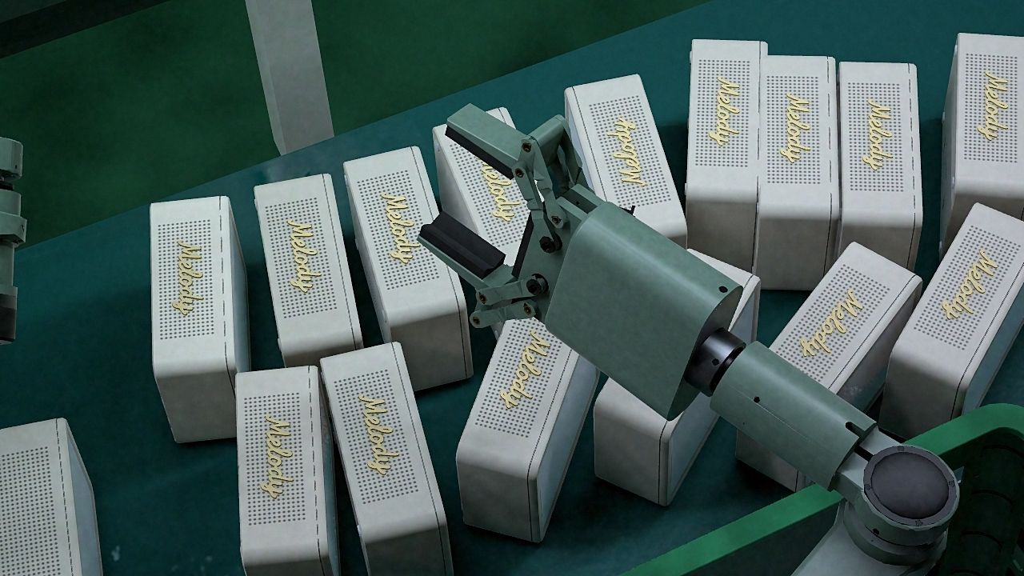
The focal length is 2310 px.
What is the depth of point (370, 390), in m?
1.477
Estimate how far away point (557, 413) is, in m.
1.464
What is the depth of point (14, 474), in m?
1.454
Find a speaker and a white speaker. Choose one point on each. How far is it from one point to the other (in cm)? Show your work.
Speaker: at (789, 207), depth ≈ 154.6 cm
White speaker: at (549, 409), depth ≈ 146.4 cm
Gap across the image ≈ 20.8 cm
Depth gap = 154.6 - 146.4 = 8.2 cm
Straight-line distance = √(gap across the image² + depth gap²) = √(20.8² + 8.2²) = 22.4 cm
